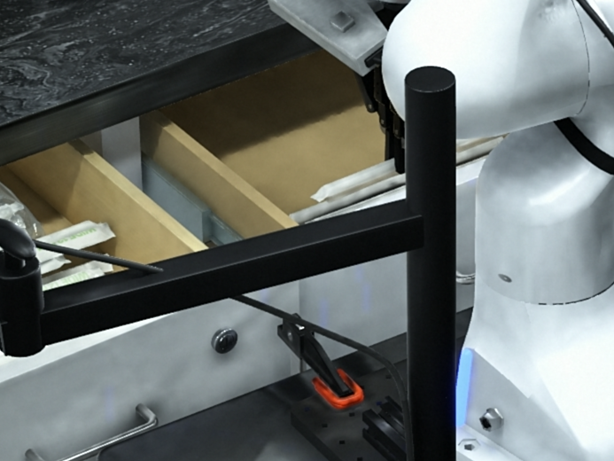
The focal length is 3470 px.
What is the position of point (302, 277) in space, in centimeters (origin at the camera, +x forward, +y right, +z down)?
(209.2, -0.3, 2.8)

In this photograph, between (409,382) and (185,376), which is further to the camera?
(185,376)

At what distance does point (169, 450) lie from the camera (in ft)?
8.89

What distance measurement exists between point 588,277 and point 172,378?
1.316 feet

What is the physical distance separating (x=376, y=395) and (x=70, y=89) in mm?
400

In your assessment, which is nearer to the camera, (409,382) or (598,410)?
(409,382)

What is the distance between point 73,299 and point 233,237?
90.4 centimetres

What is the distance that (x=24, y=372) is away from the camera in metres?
2.68

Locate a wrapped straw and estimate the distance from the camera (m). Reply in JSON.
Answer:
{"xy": [353, 181], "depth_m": 2.959}

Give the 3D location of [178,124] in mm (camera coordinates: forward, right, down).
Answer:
(3168, -117, -97)

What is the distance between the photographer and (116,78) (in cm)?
294.0

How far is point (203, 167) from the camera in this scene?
2968 mm

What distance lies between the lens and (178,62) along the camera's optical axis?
2963mm

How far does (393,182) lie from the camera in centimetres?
306.5

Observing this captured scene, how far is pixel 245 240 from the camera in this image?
6.850 feet

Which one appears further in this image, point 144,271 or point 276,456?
point 276,456

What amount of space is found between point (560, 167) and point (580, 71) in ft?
0.33

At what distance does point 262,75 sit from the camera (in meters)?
3.24
